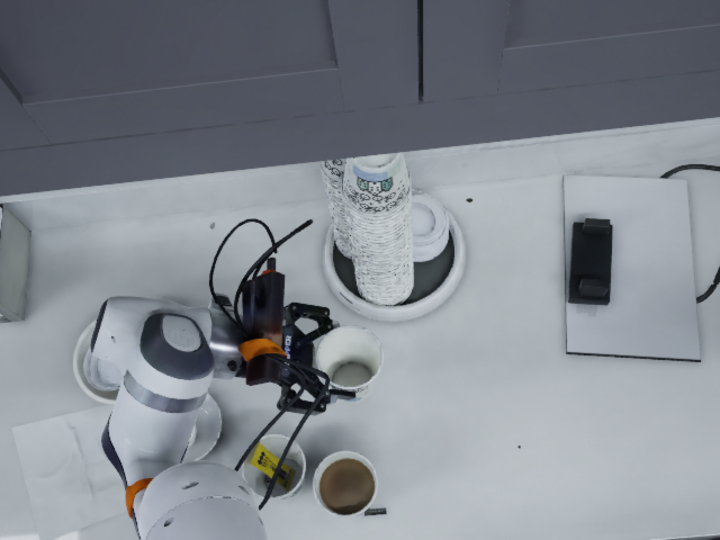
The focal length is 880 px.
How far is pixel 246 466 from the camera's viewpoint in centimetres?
122.5

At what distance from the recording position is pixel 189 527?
749mm

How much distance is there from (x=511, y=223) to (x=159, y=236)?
58.7cm

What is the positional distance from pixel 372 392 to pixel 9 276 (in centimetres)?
60.7

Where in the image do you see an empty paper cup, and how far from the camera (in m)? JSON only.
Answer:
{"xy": [360, 368], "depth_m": 1.269}

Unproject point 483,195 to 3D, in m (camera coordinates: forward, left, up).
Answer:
(1.468, -0.205, 0.124)

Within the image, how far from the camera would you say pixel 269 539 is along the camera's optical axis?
4.212 feet

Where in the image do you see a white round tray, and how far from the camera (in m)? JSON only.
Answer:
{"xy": [428, 286], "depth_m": 1.401}

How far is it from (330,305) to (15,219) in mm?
537

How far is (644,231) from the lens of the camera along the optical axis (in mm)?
1418

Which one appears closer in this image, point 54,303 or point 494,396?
point 494,396

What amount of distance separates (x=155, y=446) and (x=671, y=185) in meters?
0.93

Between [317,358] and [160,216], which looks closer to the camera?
[317,358]

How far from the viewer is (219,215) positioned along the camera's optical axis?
4.880ft

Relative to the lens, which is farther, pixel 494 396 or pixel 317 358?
pixel 494 396

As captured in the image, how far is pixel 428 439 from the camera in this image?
1323 millimetres

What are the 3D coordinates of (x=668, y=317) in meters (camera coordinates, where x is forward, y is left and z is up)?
(1.362, -0.474, -0.073)

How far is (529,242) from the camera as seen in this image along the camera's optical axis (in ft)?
4.69

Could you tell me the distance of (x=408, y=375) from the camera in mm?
1362
